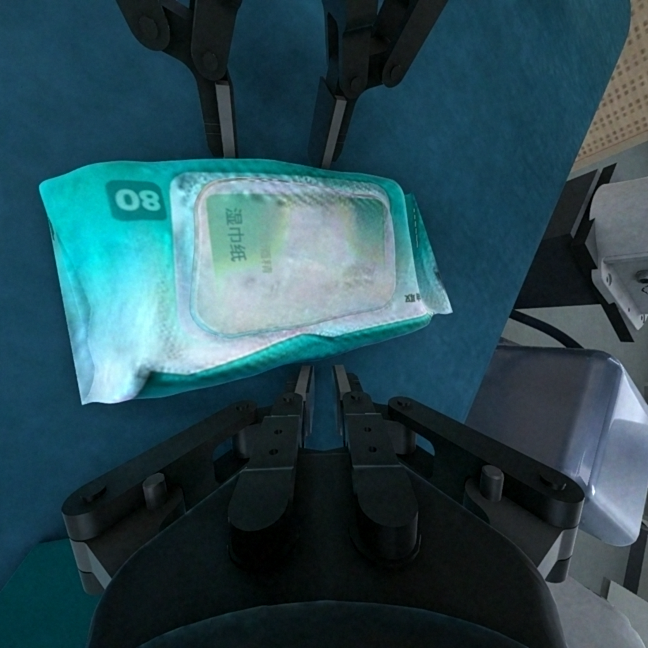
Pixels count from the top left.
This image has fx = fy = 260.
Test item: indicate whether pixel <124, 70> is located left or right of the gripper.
In the photo, pixel <124, 70> is found to the left of the gripper.

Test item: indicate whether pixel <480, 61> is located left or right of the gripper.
In the photo, pixel <480, 61> is found to the right of the gripper.

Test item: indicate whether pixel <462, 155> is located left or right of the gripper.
In the photo, pixel <462, 155> is found to the right of the gripper.

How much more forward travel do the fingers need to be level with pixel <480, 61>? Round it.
Looking down the gripper's axis, the fingertips are behind pixel <480, 61> by 17 centimetres.

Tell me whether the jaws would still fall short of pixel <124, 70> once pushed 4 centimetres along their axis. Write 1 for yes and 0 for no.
0

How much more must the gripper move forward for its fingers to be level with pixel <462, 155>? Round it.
Ignoring sideways offset, pixel <462, 155> is ahead of the fingertips along the tool axis by 13 centimetres.

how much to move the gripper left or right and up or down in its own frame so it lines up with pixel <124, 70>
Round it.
The in-plane displacement from the gripper axis to pixel <124, 70> amounts to 10 centimetres to the left and 16 centimetres up.

